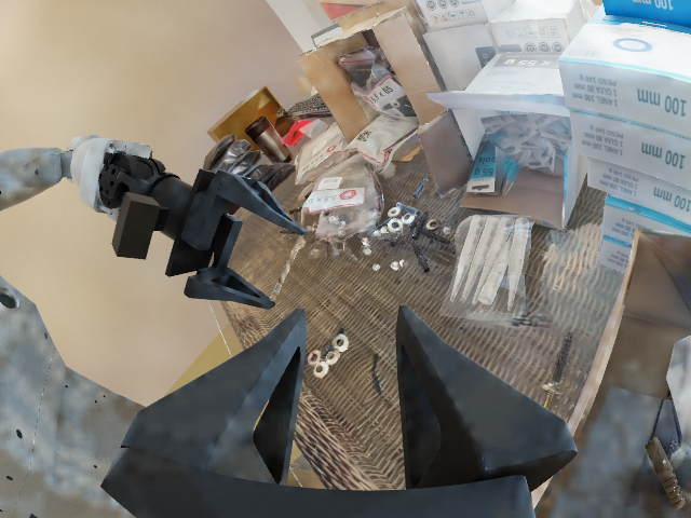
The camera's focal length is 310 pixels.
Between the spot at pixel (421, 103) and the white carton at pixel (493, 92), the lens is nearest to the white carton at pixel (493, 92).
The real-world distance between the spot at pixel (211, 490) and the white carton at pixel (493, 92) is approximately 36.4 centimetres.
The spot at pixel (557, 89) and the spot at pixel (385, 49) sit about 30.6 centimetres from each other.
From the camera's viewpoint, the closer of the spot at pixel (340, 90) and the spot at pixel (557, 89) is the spot at pixel (557, 89).
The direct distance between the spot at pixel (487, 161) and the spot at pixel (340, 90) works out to 37.6 centimetres.
